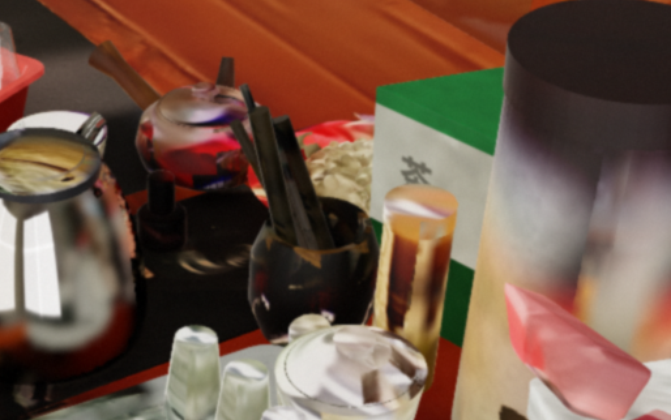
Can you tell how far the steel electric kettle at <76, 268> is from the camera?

Roughly 1172 mm.

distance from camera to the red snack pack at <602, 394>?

Roughly 1004 mm.

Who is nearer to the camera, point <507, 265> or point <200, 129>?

Point <507, 265>.

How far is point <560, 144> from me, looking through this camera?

Roughly 1010 mm.

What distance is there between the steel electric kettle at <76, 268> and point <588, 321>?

Roughly 352 mm.

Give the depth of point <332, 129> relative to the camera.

Roughly 1469 mm.

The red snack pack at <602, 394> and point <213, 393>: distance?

Roughly 268 mm.

